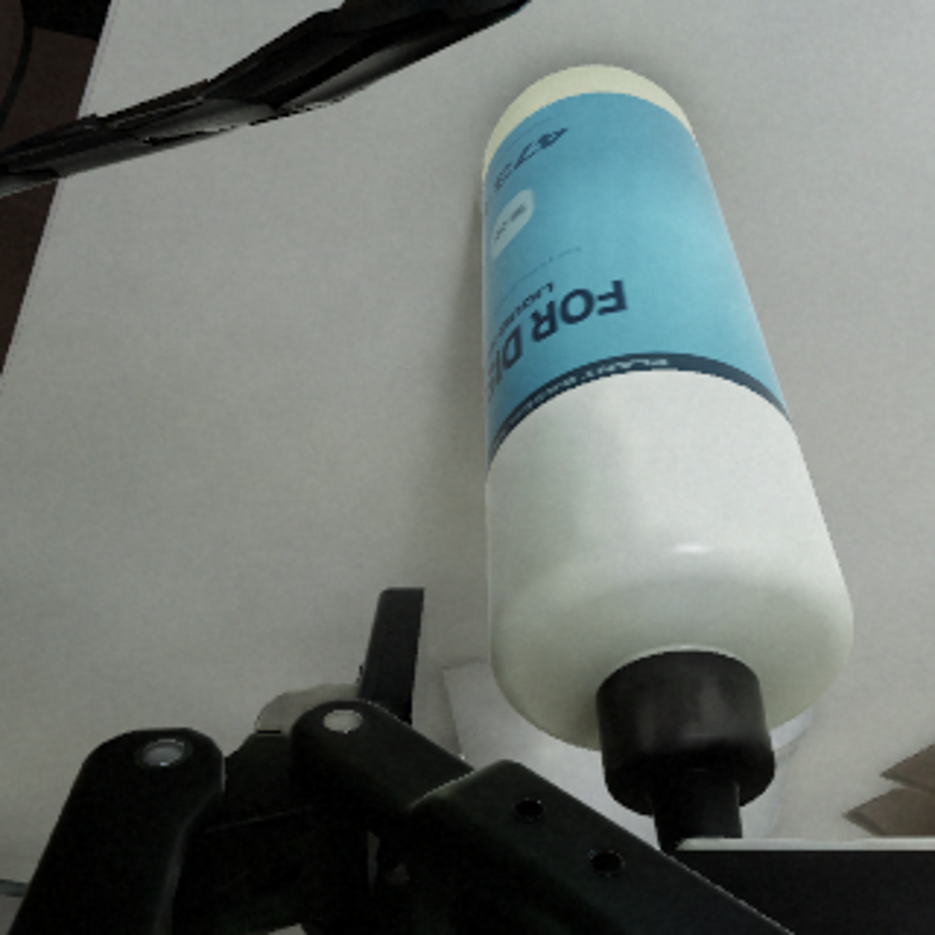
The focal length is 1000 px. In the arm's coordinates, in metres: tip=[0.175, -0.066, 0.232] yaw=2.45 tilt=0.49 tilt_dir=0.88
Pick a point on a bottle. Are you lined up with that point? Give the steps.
Bottle: pixel (626, 261)
Going straight down, the gripper lands at: (593, 144)
Gap right in the image ≈ -0.005 m (as if seen from straight overhead; perspective puts the point's pixel right of the landing spot)
Gap up in the image ≈ 0.027 m (as if seen from straight overhead; perspective puts the point's pixel below the landing spot)
Image right, in the arm's axes = (cos(yaw), sin(yaw)) = (cos(2.45), sin(2.45)) = (-0.770, 0.638)
Image up, in the arm's axes = (-sin(yaw), cos(yaw)) = (-0.638, -0.770)
Move = gap right * image right + gap up * image up = -0.005 * (-0.770, 0.638) + 0.027 * (-0.638, -0.770) = (-0.013, -0.024) m
Goal = tip + move = (0.175, -0.066) + (-0.013, -0.024) = (0.162, -0.090) m
Distance to move = sqrt((-0.013)^2 + (-0.024)^2) = 0.027 m
Lined up (within 0.02 m)? 0.027 >= 0.02, so no
